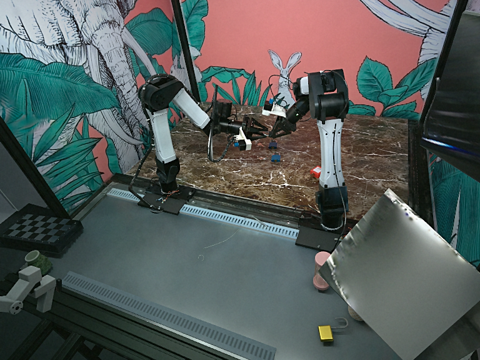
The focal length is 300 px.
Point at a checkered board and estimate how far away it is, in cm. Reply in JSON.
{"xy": [46, 235], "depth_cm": 99.6}
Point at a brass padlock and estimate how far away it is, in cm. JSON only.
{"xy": [322, 333], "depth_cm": 70.2}
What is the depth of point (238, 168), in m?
1.246
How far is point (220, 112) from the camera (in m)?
1.140
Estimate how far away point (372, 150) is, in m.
1.240
